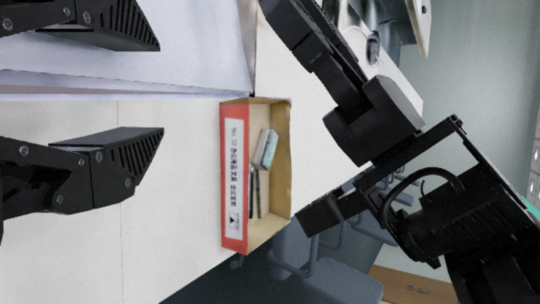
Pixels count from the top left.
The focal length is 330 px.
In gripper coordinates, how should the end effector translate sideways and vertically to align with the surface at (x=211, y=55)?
right by 22 millimetres and up by 30 millimetres
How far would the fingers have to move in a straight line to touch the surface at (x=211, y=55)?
101 millimetres
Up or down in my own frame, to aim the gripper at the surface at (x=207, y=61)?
up
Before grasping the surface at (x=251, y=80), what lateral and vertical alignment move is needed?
right by 49 millimetres and up by 11 millimetres
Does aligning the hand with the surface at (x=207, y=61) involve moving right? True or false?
true
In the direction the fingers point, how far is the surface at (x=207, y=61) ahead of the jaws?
86 millimetres
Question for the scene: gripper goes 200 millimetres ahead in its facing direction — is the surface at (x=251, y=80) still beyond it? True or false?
false
